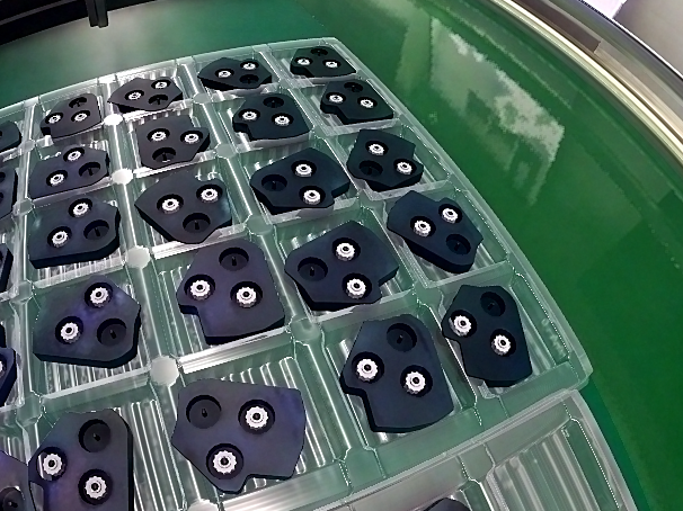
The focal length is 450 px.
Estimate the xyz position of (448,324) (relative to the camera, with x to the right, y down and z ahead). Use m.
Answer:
(0.046, 0.028, 0.188)

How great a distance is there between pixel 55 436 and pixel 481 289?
18.8cm

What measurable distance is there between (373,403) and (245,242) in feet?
0.294

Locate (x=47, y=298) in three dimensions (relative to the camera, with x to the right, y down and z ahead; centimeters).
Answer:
(-12.5, 1.6, 16.5)

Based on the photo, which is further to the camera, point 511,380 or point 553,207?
point 553,207

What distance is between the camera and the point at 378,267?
0.200 metres

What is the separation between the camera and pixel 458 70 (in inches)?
14.29

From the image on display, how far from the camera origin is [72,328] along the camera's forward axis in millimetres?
159

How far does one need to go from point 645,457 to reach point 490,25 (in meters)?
0.452

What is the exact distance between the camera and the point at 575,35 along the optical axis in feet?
1.490

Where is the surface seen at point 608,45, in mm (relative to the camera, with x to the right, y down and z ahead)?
(330, -260, 453)

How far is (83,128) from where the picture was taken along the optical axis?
23.7cm

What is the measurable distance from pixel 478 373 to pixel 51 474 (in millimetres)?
171

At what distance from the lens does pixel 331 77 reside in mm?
298

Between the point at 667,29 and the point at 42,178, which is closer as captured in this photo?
the point at 42,178

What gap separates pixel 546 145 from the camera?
314mm

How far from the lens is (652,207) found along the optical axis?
29.9 cm

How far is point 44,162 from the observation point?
0.216 meters

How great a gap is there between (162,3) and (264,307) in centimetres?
38.1

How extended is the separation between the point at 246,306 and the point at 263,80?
17.3 centimetres

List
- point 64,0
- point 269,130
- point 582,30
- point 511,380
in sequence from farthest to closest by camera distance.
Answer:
point 582,30 > point 64,0 > point 269,130 > point 511,380

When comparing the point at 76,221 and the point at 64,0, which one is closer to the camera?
the point at 76,221

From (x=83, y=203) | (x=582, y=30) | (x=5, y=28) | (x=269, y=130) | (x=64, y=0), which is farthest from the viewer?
(x=582, y=30)
